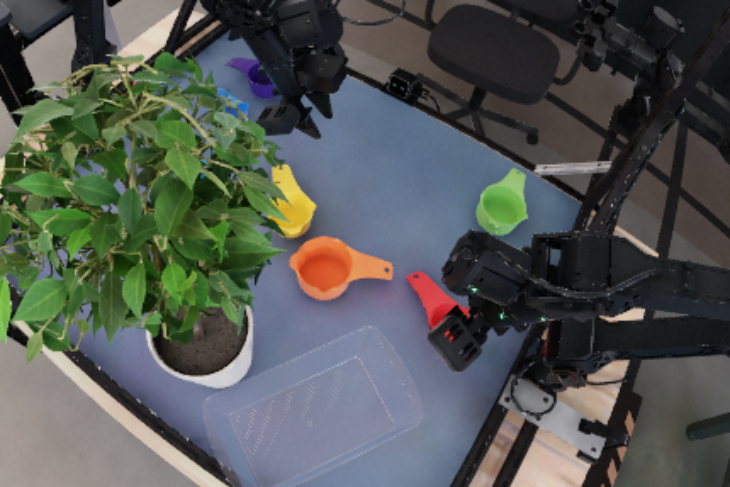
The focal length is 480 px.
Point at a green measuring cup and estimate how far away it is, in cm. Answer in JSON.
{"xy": [493, 206], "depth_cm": 81.9}
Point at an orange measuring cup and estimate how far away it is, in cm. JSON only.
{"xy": [316, 279], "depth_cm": 72.7}
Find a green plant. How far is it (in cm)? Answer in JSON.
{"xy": [207, 218], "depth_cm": 28.5}
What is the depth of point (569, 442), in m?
0.635
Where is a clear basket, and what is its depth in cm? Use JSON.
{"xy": [267, 442], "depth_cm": 61.5}
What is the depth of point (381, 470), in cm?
62.1
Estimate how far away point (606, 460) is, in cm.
147.6
